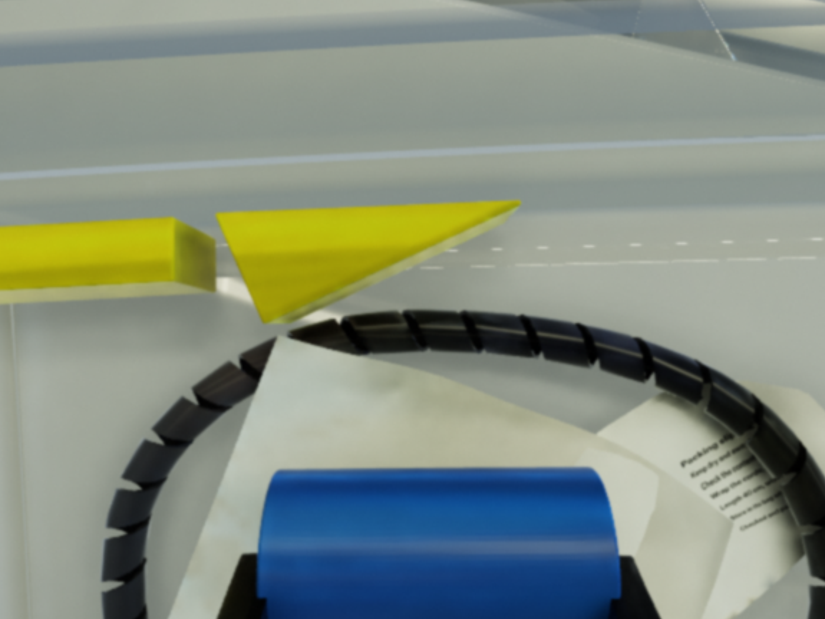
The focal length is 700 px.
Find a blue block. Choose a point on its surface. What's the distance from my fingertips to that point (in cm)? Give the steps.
Where the fingertips would meet: at (435, 583), depth: about 13.3 cm
Blue block: at (360, 549), depth: about 11.4 cm
Ahead = object depth - fingertip depth = 11.4 - 13.3 = -1.9 cm
Right of the fingertips: about -1.3 cm
Down from the fingertips: about -1.4 cm
Total distance = sqrt(ahead^2 + right^2 + down^2) = sqrt((-1.9)^2 + (-1.3)^2 + (-1.4)^2) = 2.7 cm
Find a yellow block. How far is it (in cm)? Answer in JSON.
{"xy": [366, 241], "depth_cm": 14.6}
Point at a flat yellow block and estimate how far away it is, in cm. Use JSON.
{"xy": [38, 252], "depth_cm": 14.8}
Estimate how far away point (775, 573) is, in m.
0.174
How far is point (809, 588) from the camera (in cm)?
17.0
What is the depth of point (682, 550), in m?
0.174
